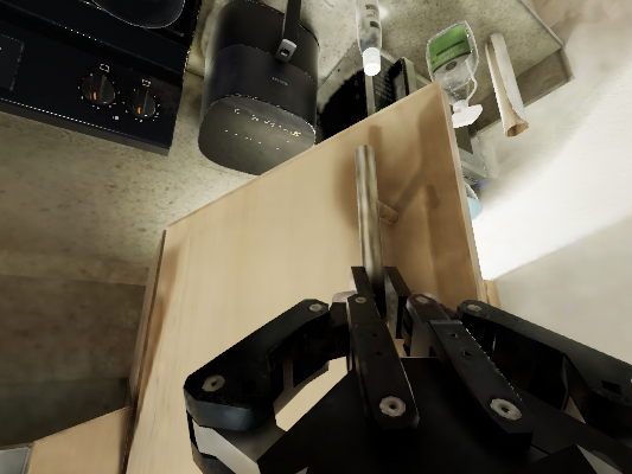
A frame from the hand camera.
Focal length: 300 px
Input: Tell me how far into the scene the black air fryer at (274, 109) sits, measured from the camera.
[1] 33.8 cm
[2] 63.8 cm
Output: 2
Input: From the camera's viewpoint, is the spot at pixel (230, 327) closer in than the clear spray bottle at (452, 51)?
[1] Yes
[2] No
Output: 1
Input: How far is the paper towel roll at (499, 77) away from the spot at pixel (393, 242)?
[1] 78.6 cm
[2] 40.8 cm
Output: 1
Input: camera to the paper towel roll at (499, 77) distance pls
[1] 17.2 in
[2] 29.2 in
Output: 2
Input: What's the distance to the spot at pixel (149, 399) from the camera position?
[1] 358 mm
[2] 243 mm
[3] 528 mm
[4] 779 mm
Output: 1
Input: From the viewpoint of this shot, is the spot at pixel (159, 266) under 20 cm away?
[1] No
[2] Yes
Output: 1
